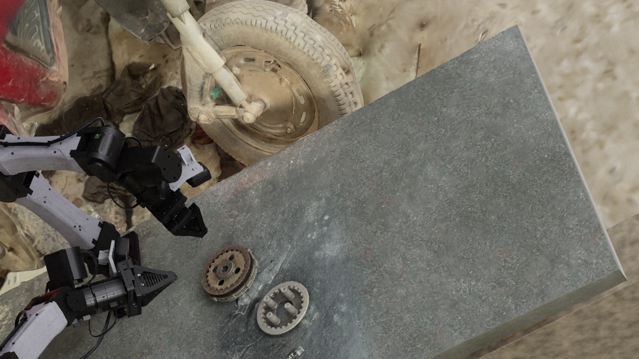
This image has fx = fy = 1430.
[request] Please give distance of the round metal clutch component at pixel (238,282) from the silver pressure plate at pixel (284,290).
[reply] Close to 0.12m.
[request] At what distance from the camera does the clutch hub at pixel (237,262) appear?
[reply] Its depth is about 2.73m.
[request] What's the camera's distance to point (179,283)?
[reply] I'd say 2.82m.
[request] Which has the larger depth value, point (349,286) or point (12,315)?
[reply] Probably point (12,315).
